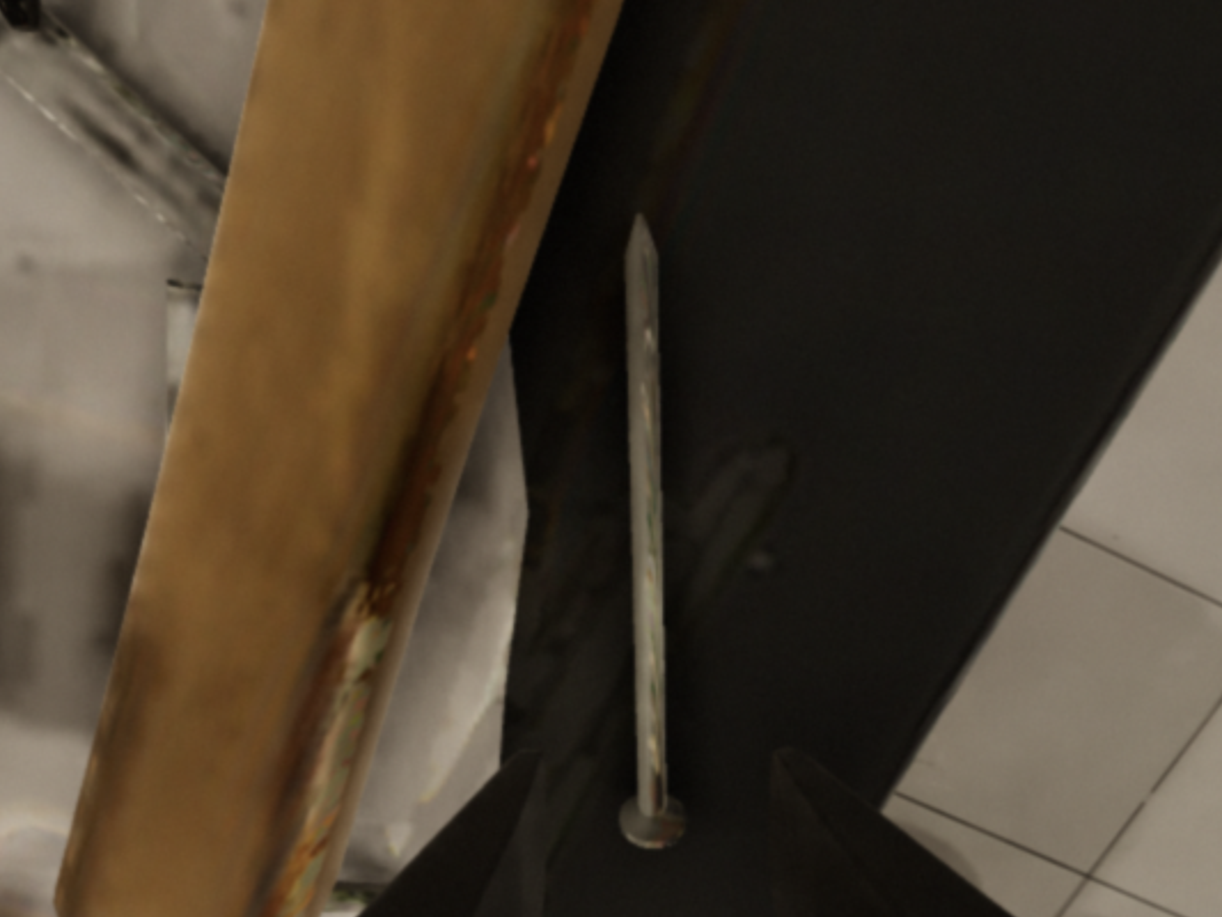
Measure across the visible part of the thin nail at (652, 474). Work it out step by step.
Actual size ≈ 8.5 cm
Edges: (652, 240), (652, 848)
Size in pixels = 848 - 240 = 608 px
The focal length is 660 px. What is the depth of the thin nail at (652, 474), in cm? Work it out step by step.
Distance from the camera = focal length × actual size / size in pixels = 660 × 8.5 / 608 = 9.2 cm
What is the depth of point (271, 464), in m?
0.065
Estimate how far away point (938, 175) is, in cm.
8.3
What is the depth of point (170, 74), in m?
0.080
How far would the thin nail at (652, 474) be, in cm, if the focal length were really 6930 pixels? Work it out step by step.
Distance from the camera = focal length × actual size / size in pixels = 6930 × 8.5 / 608 = 96.9 cm
